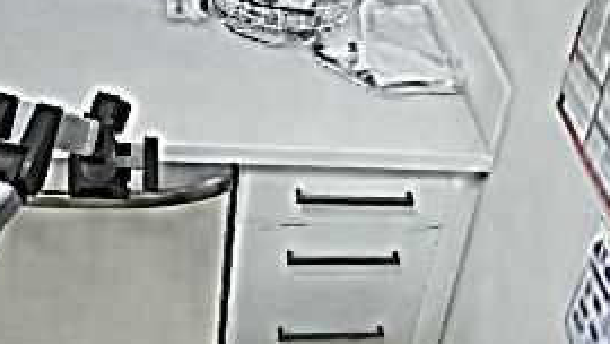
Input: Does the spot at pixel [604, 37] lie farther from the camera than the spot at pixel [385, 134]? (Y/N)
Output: N
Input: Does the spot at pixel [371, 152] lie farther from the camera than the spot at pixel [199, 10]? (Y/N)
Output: N
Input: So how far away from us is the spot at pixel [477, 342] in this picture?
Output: 2.00 m
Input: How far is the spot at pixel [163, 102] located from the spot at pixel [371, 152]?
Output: 0.41 m
